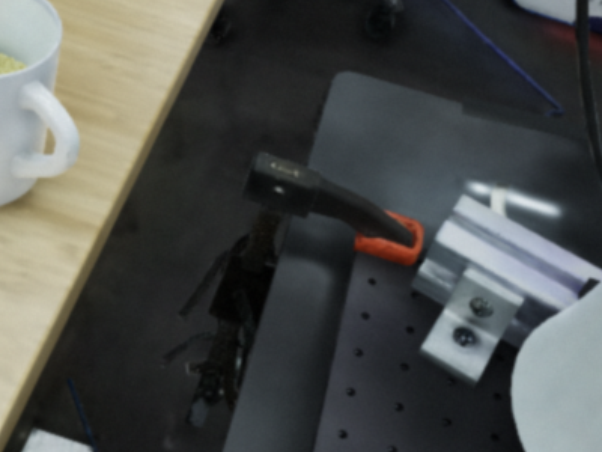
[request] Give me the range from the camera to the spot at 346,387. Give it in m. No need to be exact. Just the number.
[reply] 0.5
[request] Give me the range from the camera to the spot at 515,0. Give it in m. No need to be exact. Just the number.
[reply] 2.1
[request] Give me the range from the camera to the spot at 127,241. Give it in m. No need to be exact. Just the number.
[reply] 1.4
